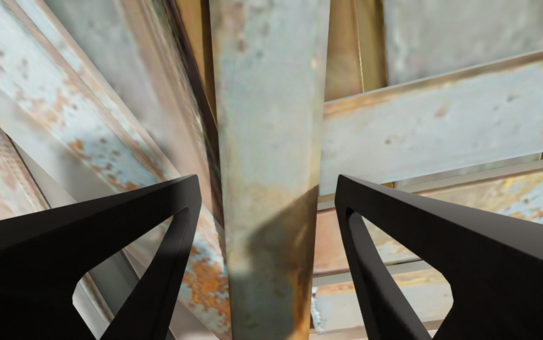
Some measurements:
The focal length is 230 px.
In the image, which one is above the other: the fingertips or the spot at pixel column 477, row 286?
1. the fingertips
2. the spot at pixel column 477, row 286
1. the fingertips
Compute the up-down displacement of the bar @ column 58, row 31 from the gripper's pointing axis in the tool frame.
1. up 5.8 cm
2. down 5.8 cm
1. up 5.8 cm
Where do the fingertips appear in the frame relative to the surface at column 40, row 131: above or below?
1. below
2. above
1. below
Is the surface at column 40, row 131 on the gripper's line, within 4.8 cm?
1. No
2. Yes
1. No
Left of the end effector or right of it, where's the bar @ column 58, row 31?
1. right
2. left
2. left
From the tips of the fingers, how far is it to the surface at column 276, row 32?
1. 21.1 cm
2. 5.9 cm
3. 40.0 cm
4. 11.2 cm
2. 5.9 cm
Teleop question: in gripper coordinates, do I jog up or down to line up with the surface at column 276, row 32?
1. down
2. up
2. up
